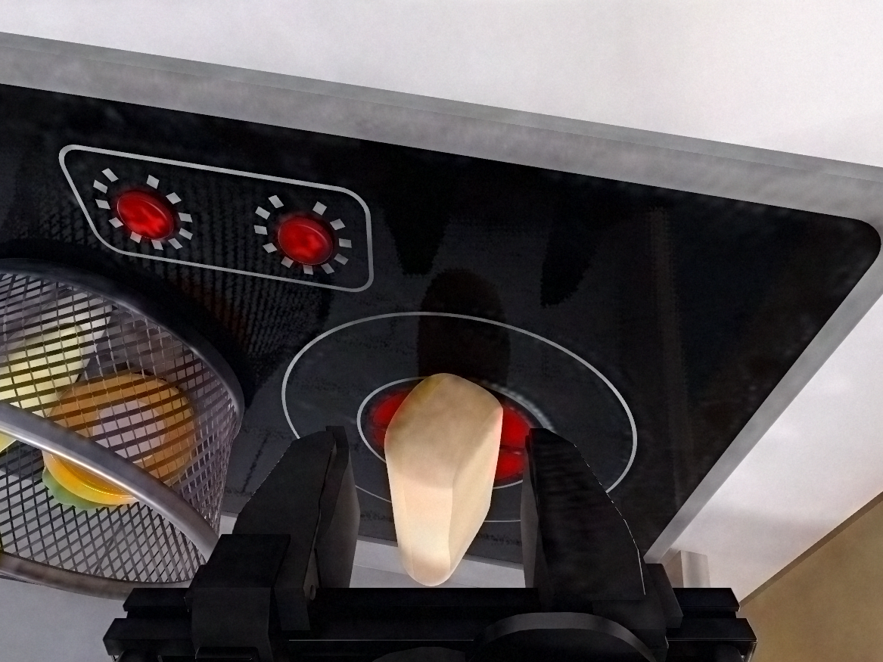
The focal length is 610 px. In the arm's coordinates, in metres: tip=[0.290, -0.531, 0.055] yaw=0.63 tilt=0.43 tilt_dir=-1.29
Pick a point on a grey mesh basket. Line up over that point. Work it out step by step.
Grey mesh basket: pixel (17, 297)
Going straight down, the gripper lands at: (458, 377)
Offset right in the image ≈ -0.121 m
Offset up in the image ≈ 0.008 m
Image right, in the arm's axes = (cos(yaw), sin(yaw)) = (cos(0.63), sin(0.63)) = (0.808, 0.589)
Image up, in the arm's axes = (-sin(yaw), cos(yaw)) = (-0.589, 0.808)
Move = offset right × image right + offset up × image up = -0.121 × (0.808, 0.589) + 0.008 × (-0.589, 0.808) = (-0.102, -0.065) m
New position = tip + move = (0.290, -0.531) + (-0.102, -0.065) = (0.188, -0.596) m
Length of the move = √((-0.102)² + (-0.065)²) = 0.121 m
Lined up before moving (within 0.02 m)? 0.121 ≥ 0.02, so no
